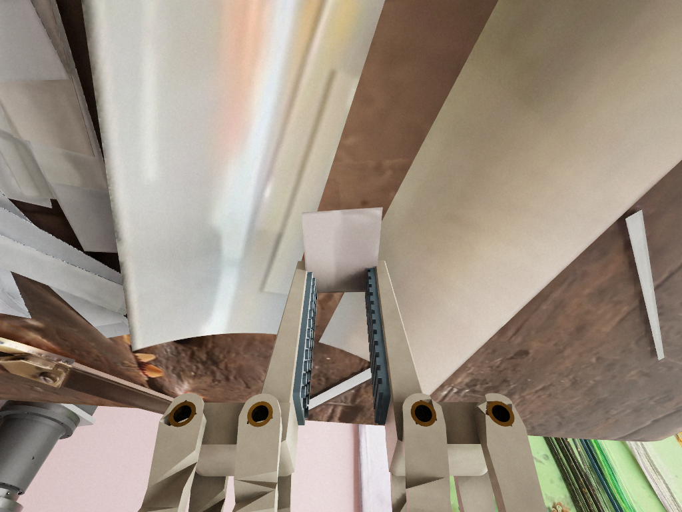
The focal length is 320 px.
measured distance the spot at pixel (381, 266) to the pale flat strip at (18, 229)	16.7 centimeters
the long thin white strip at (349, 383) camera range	23.8 centimeters
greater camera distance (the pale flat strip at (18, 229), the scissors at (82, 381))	The scissors
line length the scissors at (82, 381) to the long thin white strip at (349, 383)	18.8 centimeters
